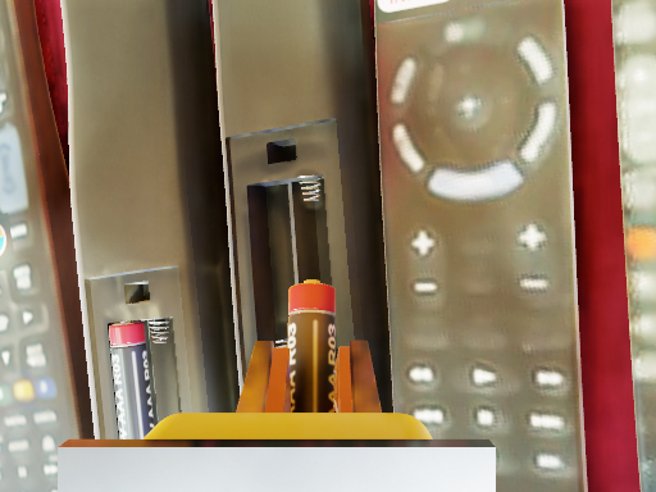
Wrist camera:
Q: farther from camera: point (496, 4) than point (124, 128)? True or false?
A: false
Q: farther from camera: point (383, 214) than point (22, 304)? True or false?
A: false
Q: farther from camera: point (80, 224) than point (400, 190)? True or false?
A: true
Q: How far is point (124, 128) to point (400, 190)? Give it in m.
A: approx. 0.08 meters
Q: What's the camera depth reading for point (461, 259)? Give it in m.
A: approx. 0.17 meters
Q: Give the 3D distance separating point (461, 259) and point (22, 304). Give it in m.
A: approx. 0.14 meters
